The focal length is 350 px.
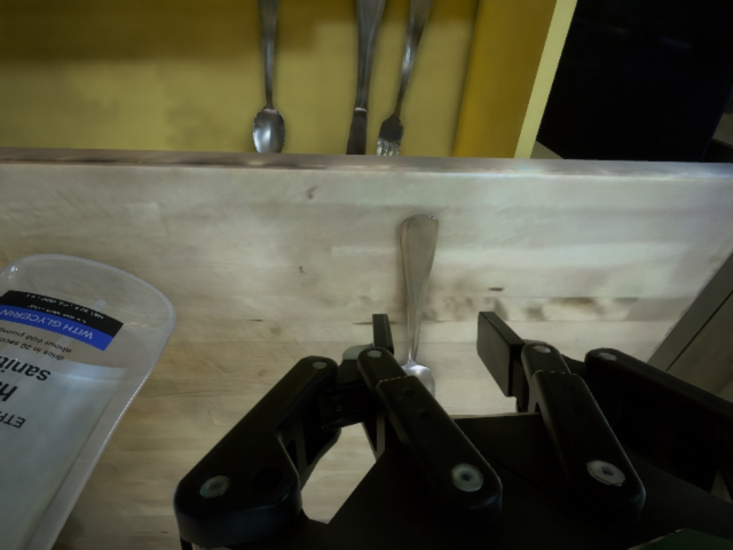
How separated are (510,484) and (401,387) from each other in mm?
31

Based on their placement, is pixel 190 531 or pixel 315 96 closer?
pixel 190 531

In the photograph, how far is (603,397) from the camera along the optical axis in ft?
0.358

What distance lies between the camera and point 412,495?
0.223 ft

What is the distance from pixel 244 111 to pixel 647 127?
2.405 feet

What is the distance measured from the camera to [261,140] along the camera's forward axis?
38.9 centimetres

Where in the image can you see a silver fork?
(394, 126)

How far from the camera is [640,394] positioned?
10.7 cm

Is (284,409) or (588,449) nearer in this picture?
(588,449)

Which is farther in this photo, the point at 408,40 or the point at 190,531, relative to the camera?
the point at 408,40

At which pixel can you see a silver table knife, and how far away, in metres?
[367, 37], 0.337 metres

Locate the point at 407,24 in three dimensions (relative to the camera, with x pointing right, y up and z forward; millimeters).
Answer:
(39, 241, 338)

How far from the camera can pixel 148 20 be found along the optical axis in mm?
331

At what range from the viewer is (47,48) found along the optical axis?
0.342 meters

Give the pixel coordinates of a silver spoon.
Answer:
(422, 242)

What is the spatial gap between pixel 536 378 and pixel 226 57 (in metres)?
0.399

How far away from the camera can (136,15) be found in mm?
328

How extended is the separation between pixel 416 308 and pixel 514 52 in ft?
0.663

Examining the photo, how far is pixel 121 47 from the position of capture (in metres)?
0.343

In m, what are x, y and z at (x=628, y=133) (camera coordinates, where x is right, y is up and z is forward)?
(0.529, 0.286, 0.711)
